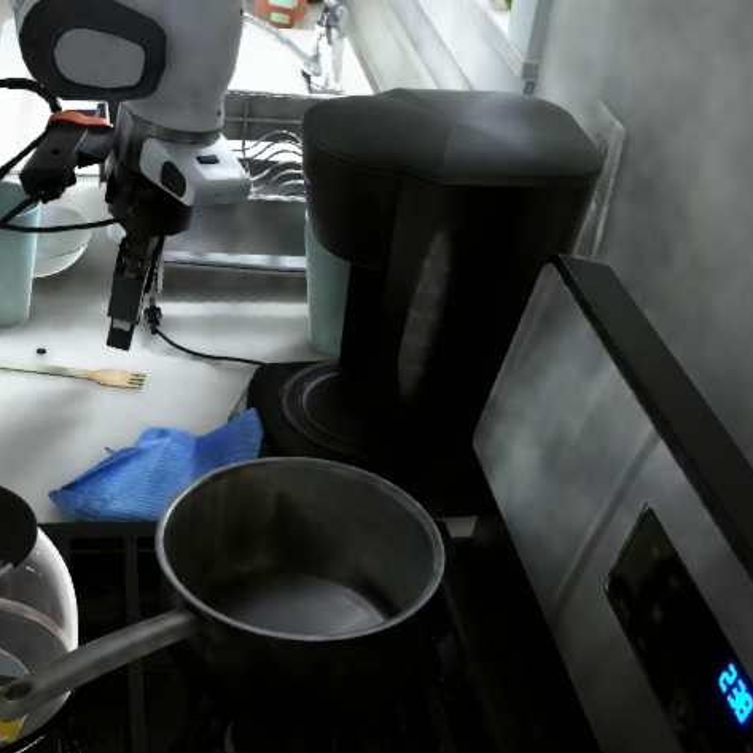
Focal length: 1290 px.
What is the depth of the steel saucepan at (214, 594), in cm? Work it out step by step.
Real span ≈ 16.8 cm
Edge pixels: (213, 703), (217, 468)
Apparent span = sqrt((217 - 213)^2 + (703 - 468)^2) = 235 px
Depth = focal length * real span / apparent span = 1290 * 16.8 / 235 = 92.2 cm
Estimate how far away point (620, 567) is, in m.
0.762
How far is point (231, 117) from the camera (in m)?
1.606
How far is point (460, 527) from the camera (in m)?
1.108
